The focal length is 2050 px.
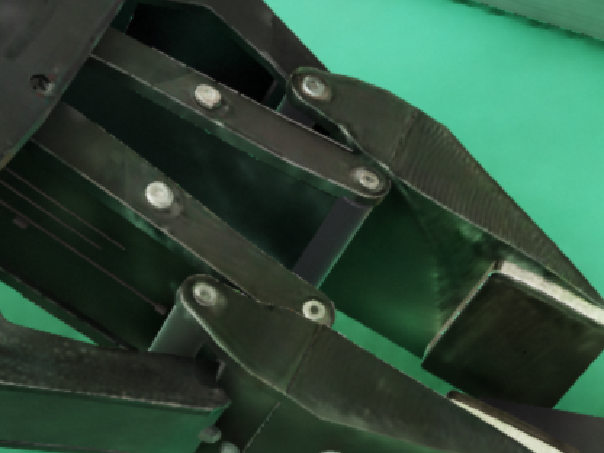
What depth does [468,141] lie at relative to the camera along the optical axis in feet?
1.302

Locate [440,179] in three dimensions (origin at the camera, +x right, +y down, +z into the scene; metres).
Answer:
(0.021, -0.007, 0.308)

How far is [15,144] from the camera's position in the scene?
268 millimetres

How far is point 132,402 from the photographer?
273 mm

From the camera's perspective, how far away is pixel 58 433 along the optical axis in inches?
10.99

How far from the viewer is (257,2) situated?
32.7 centimetres

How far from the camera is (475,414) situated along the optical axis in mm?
287

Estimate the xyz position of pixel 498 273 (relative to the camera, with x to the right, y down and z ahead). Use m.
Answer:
(0.029, 0.007, 0.306)

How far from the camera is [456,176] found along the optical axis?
1.018 ft

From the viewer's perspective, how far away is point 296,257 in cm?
31.3

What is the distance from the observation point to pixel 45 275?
0.303 meters
